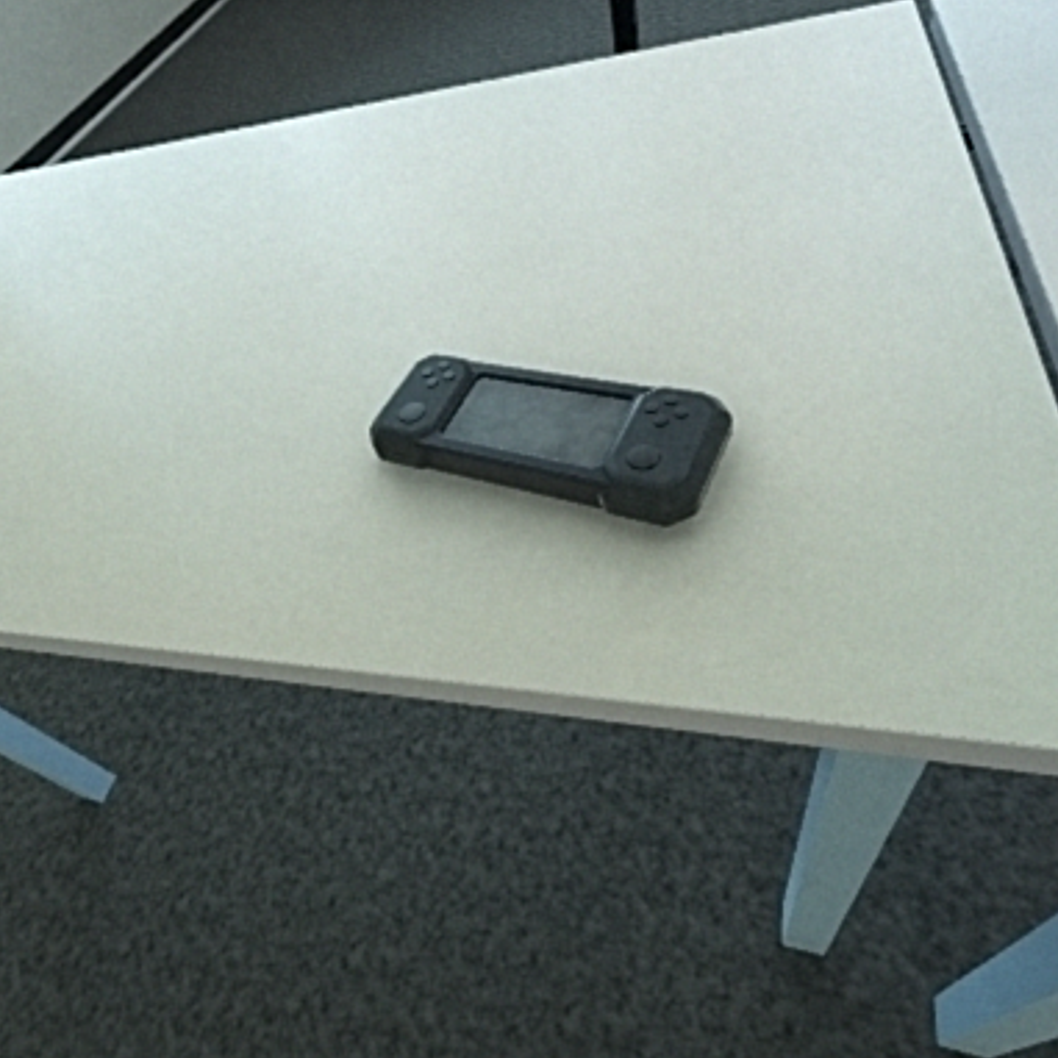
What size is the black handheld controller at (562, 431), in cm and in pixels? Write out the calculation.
True span ≈ 19.8 cm
Opposite edges: (394, 393), (718, 468)
Span in pixels = √((718 − 394)² + (468 − 393)²) = 333 px
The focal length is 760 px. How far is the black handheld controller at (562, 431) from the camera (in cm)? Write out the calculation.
Depth = focal length × true span / span in pixels = 760 × 19.8 / 333 = 45.2 cm
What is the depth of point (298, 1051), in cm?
96.2
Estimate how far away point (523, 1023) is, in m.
0.91
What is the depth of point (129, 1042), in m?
1.02
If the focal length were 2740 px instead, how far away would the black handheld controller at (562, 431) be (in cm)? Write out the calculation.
Depth = focal length × true span / span in pixels = 2740 × 19.8 / 333 = 162.9 cm
